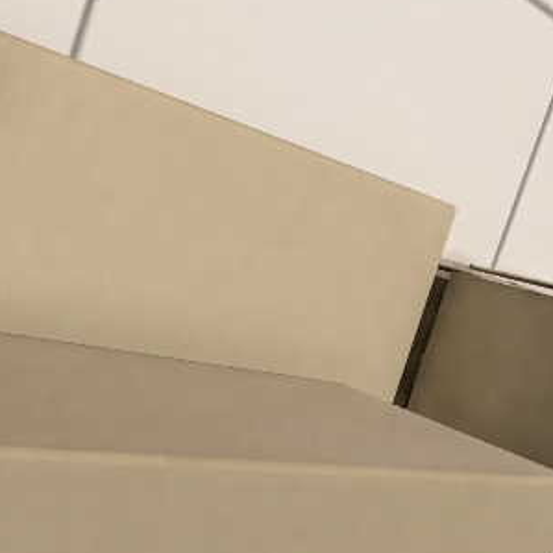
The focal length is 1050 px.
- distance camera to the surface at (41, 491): 118 mm.
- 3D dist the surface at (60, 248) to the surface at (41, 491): 85 mm.
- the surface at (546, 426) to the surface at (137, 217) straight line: 109 mm.
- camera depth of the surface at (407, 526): 163 mm.
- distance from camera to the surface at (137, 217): 207 mm.
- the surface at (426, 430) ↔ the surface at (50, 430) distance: 97 mm.
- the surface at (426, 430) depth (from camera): 205 mm.
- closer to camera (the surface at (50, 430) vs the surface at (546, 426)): The surface at (50, 430).
